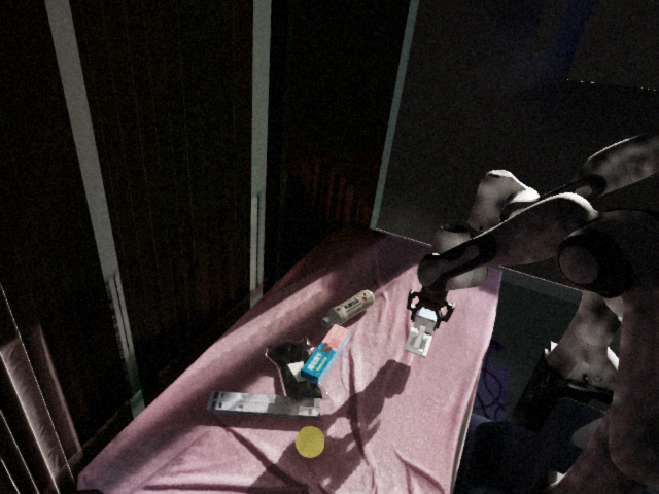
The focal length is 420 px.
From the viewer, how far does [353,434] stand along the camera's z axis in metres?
1.07

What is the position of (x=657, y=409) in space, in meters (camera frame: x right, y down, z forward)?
(0.530, 0.262, 0.687)

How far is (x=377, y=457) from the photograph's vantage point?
1.03 metres

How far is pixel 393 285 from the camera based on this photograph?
5.378 feet

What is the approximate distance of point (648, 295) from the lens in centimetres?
66.5

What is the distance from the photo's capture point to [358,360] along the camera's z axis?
1.29 m

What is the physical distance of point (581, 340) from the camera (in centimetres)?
123.5

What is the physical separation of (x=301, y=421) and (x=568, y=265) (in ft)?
2.42

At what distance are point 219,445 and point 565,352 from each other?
3.356 ft

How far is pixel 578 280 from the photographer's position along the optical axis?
70.0 centimetres

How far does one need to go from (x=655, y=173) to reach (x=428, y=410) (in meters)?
0.83

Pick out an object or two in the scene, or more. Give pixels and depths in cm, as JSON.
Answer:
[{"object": "yellow ball", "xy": [314, 446], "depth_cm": 97.4}, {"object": "white drink bottle", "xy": [341, 316], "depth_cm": 137.8}, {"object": "plastic bag", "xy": [298, 384], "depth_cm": 115.5}, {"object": "long grey bar", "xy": [299, 411], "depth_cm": 109.5}, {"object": "white phone stand", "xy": [423, 341], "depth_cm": 131.4}]

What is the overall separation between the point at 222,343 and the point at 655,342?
1.05 m

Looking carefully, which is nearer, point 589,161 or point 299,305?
point 589,161

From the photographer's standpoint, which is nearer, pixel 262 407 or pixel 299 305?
pixel 262 407

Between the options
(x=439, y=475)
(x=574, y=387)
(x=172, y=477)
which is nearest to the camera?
(x=172, y=477)

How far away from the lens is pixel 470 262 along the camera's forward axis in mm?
930

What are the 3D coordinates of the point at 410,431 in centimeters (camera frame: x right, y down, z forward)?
(21.0, 48.0, 110.3)
